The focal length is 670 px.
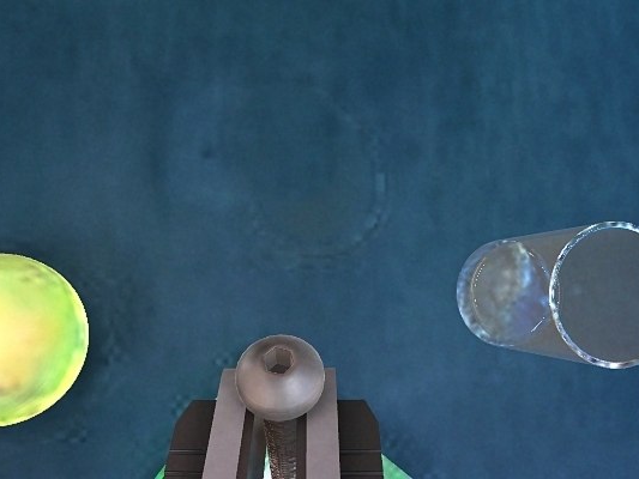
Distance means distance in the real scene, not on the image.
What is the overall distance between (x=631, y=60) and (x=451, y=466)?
237mm

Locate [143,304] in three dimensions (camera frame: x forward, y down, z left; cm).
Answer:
(31.1, 3.0, 8.1)

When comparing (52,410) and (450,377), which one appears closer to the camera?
(52,410)

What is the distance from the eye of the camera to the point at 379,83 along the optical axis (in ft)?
1.10

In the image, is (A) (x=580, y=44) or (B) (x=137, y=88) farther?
(A) (x=580, y=44)

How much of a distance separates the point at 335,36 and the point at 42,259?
0.17 metres

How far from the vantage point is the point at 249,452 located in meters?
0.10

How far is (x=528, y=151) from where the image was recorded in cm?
35.0

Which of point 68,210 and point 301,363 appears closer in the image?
point 301,363

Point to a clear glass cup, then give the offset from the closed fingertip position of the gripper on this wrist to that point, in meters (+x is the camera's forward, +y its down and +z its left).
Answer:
[628, 299], offset (0.165, -0.009, -0.138)

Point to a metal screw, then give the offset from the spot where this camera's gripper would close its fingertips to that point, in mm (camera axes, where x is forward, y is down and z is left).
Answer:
(272, 382), offset (-14, -12, 0)

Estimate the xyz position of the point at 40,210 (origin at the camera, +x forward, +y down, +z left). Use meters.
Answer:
(0.304, -0.013, 0.126)

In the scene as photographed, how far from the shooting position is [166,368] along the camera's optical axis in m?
0.31

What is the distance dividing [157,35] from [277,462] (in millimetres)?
243

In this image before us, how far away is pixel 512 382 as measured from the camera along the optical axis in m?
0.34

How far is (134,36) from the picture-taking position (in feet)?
1.03

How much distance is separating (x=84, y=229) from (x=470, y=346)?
7.71 inches

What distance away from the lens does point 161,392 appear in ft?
1.02

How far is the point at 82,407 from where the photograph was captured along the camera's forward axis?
0.997 ft
